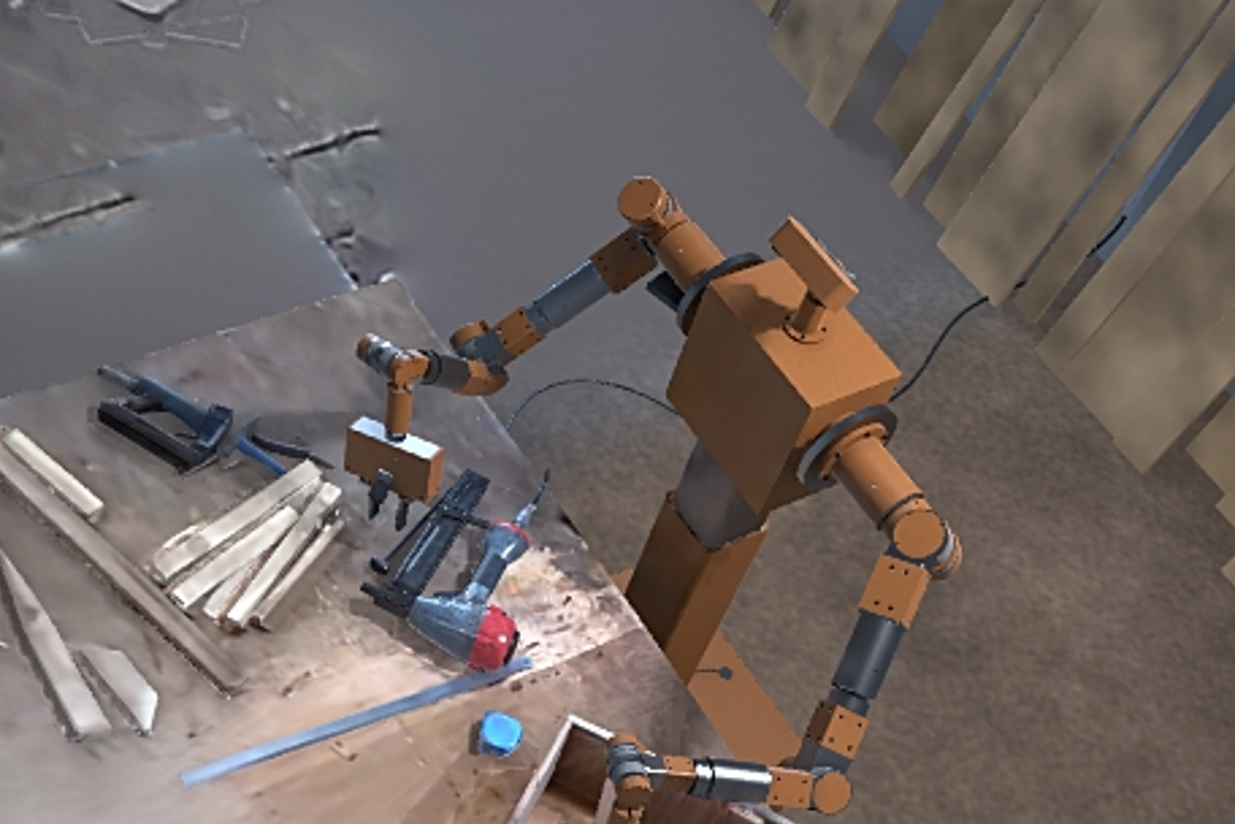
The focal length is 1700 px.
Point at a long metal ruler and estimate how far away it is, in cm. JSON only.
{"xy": [283, 744], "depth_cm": 268.9}
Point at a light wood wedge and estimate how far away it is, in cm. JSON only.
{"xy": [33, 630], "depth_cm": 272.6}
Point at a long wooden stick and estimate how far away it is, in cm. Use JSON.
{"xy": [112, 562], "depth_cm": 281.7}
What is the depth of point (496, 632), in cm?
274.9
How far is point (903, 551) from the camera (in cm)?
240.4
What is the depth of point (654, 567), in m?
3.022
